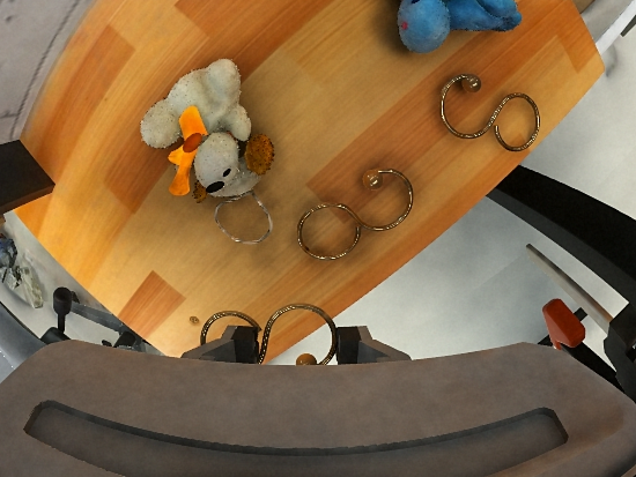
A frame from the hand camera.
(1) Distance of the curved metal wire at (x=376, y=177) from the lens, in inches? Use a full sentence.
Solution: Along the camera's viewing axis, the curved metal wire at (x=376, y=177) is 5.7 inches out.
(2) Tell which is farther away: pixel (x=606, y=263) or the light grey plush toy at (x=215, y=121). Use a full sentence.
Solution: Of the pair pixel (x=606, y=263) and the light grey plush toy at (x=215, y=121), the one farther out is pixel (x=606, y=263).
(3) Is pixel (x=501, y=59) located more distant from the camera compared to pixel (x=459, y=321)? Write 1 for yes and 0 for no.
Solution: 0
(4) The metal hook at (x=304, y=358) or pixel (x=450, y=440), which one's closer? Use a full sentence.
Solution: From the camera's viewpoint, the closer of pixel (x=450, y=440) and the metal hook at (x=304, y=358) is pixel (x=450, y=440).
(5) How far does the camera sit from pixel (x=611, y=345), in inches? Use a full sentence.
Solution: The z-distance from the camera to pixel (x=611, y=345) is 4.9 inches.
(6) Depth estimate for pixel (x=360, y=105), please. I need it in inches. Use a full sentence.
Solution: The camera depth at pixel (x=360, y=105) is 5.5 inches.
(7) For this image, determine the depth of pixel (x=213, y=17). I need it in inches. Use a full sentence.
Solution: In this image, the depth of pixel (x=213, y=17) is roughly 4.6 inches.
